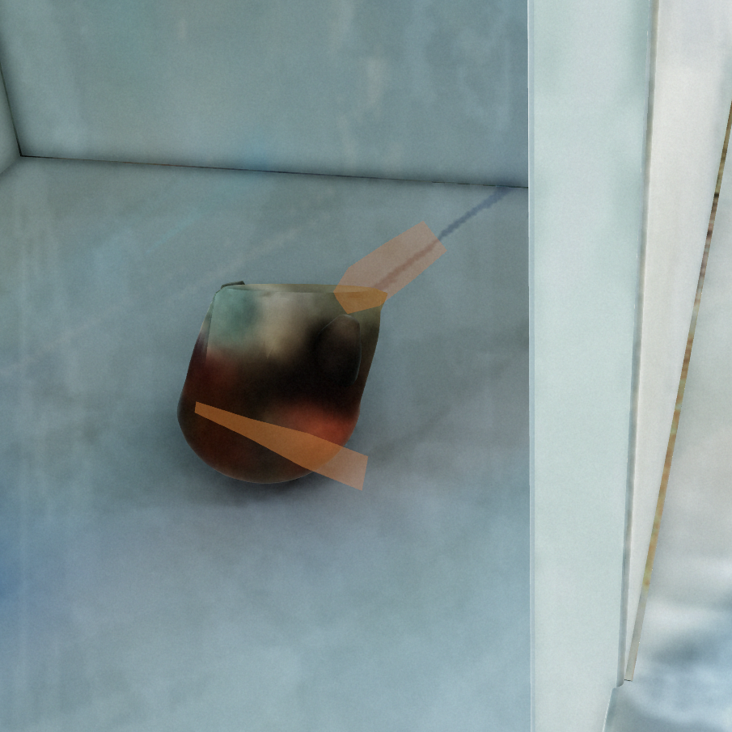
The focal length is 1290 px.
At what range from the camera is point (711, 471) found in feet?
0.494

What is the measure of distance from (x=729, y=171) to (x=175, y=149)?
0.259m

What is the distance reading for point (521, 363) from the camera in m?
0.325

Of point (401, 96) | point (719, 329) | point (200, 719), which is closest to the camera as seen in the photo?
point (719, 329)

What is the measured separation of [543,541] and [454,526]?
160mm

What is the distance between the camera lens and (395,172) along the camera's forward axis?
1.367ft

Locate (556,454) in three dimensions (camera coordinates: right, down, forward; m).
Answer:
(0.016, 0.008, 0.111)

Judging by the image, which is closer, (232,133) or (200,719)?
(200,719)

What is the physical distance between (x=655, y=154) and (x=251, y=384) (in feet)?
0.594

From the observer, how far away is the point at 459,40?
38.5cm

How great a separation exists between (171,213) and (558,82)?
1.074ft

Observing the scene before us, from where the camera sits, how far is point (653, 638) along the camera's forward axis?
0.130m

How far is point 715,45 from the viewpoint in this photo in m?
0.163

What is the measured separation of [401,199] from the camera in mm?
406

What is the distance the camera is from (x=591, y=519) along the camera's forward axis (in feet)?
0.375

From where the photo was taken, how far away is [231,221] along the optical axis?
40.2 cm

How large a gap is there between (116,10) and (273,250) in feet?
0.331

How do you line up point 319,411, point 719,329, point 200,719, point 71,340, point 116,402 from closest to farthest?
point 719,329, point 200,719, point 319,411, point 116,402, point 71,340

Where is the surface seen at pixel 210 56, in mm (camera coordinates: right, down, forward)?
(-50, -100, 412)

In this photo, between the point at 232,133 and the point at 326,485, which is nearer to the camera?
the point at 326,485

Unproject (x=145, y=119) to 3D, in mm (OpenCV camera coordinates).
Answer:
(-75, -84, 433)

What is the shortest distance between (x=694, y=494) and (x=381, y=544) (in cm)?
13.3

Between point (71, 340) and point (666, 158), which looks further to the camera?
point (71, 340)
